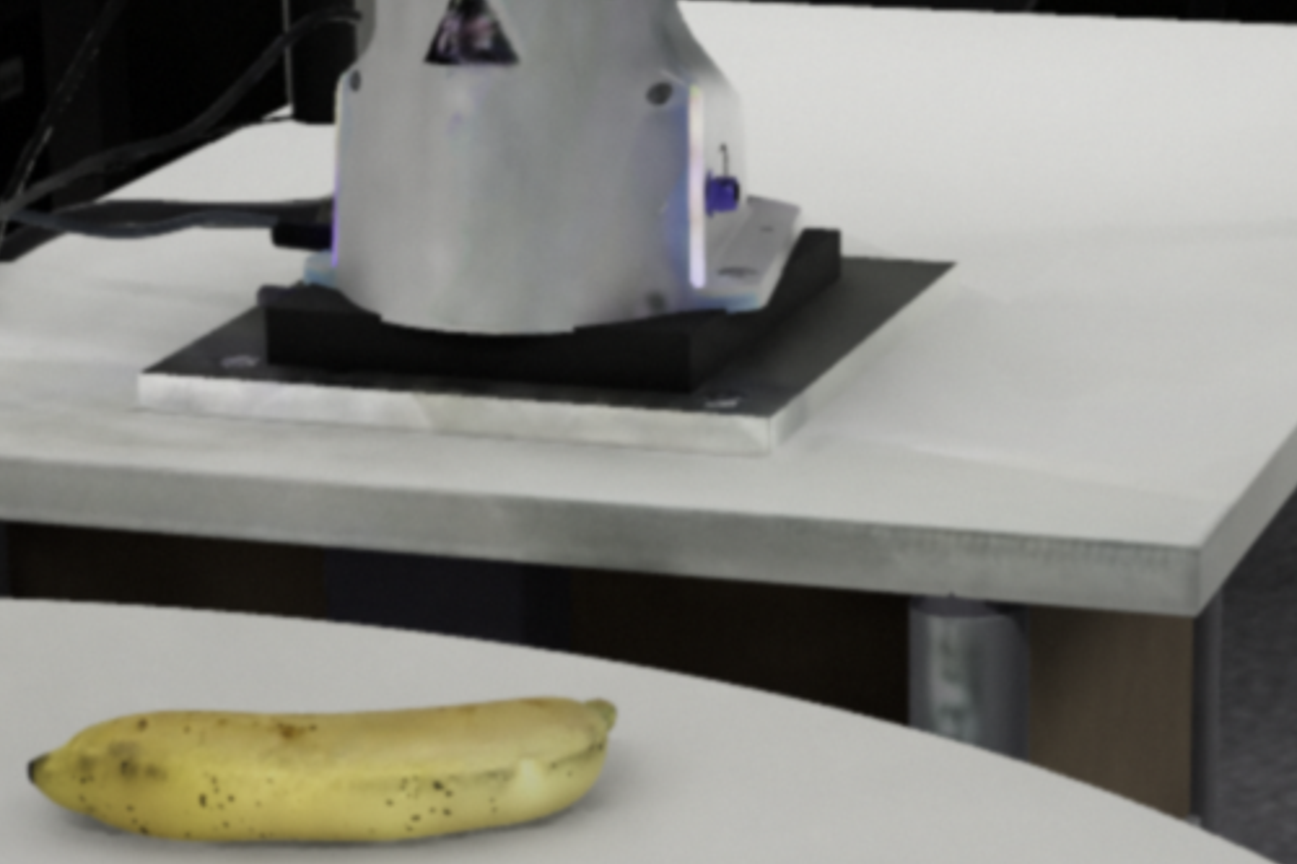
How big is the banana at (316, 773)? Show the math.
True size ~ 17.3 cm
Edges: (33, 785), (604, 762)
Apparent size = sqrt((604 - 33)**2 + (785 - 762)**2) = 571 px
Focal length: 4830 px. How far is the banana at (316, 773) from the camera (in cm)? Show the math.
Depth = focal length * true size / apparent size = 4830 * 17.3 / 571 = 146.3 cm
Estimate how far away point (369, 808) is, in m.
1.44
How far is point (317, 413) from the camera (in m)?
1.81
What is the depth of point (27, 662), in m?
1.63
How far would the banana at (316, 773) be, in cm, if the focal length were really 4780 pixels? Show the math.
Depth = focal length * true size / apparent size = 4780 * 17.3 / 571 = 144.8 cm
